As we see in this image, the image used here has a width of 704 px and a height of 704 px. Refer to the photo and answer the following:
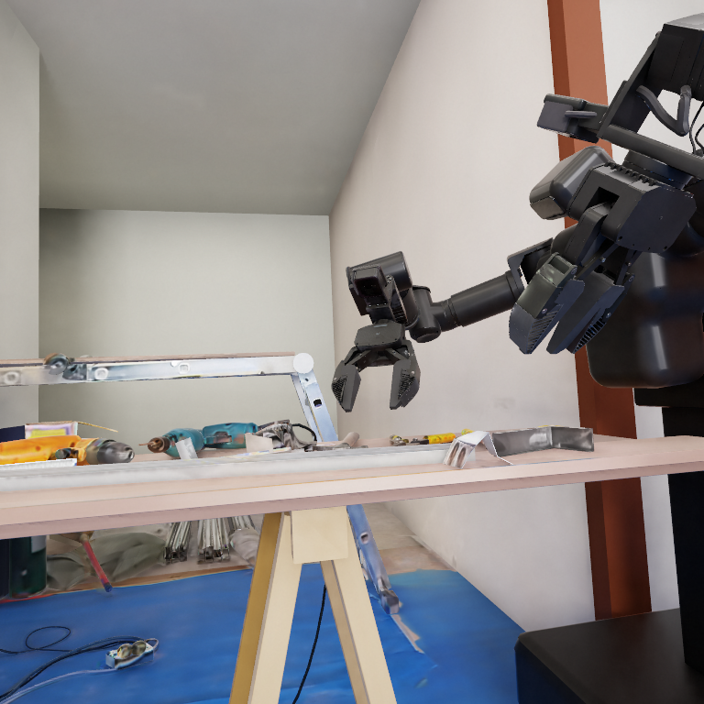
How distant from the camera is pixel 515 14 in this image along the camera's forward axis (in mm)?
1563

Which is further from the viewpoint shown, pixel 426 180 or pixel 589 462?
pixel 426 180

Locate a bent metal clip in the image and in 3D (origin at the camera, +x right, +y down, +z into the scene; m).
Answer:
(468, 441), at (0.157, 0.120, 0.656)

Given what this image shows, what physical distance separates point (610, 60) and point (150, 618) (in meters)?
2.466

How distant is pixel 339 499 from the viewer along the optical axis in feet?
2.011

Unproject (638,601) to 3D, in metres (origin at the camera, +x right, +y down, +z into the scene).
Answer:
(0.720, 0.627, 1.226)

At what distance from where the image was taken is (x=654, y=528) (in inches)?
55.04

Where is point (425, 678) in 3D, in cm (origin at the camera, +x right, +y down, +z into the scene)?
(20.9, 92.5, 138.1)

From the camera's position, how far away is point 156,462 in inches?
26.75

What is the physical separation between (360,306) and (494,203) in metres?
1.023

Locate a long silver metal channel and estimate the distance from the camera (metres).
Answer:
[347,458], 0.674 metres

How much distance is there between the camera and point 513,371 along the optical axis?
163.8cm

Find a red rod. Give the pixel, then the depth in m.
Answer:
[103,577], 2.105 m

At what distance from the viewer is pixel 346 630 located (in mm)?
1037

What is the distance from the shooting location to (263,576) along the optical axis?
1.013 m

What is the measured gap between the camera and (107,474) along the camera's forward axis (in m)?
0.637

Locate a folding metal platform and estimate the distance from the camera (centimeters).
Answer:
[251, 365], 185.7 centimeters

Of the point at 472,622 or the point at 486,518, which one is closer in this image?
the point at 472,622

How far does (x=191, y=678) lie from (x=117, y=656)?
25.2 centimetres

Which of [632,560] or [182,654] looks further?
[182,654]

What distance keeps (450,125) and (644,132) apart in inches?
31.88
